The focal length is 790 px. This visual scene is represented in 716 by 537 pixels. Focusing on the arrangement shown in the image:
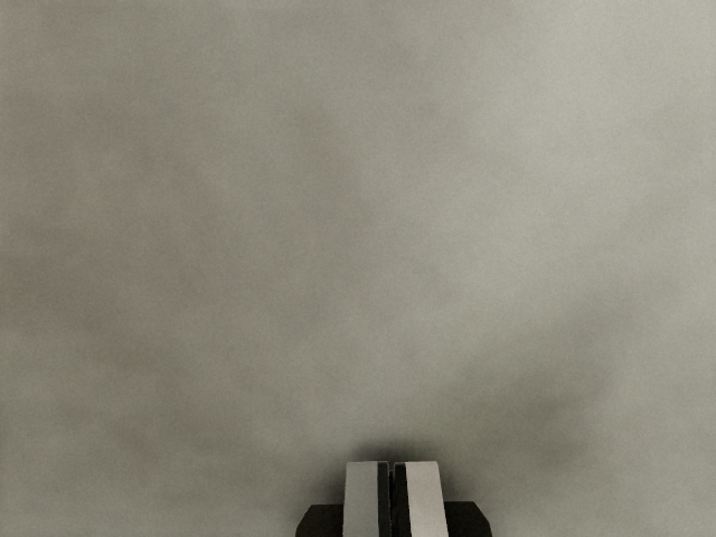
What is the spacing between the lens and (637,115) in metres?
0.109

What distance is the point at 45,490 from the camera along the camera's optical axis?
0.132m

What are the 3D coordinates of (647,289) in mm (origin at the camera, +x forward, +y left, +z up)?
(119, -44, -3)

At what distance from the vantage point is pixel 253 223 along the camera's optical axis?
115 millimetres

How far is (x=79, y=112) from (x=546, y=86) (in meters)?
0.064

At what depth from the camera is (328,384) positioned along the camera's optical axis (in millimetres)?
125

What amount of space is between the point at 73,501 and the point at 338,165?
73 millimetres

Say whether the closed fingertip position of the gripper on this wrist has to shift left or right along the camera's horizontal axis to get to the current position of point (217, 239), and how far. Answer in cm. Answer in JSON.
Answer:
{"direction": "left", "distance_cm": 2.6}

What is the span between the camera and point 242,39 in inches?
4.16

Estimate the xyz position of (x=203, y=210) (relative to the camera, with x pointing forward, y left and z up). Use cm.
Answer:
(11.4, 2.3, 0.8)

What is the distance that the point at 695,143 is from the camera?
111 mm

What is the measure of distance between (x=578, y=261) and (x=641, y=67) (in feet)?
0.094

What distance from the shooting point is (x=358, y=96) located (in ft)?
0.356

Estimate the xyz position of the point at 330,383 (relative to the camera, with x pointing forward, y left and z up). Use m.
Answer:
(0.125, 0.004, -0.018)

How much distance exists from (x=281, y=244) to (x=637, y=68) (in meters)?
0.055

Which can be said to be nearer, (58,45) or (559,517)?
(58,45)

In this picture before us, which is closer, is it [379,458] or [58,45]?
[58,45]

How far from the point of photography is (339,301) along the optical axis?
0.392 ft

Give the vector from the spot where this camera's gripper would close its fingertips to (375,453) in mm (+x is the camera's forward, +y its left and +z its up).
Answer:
(2, 3, 8)

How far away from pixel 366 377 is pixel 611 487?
0.046 metres

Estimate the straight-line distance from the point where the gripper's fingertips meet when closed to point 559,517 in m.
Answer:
0.030

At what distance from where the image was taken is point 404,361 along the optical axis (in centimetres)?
12.3
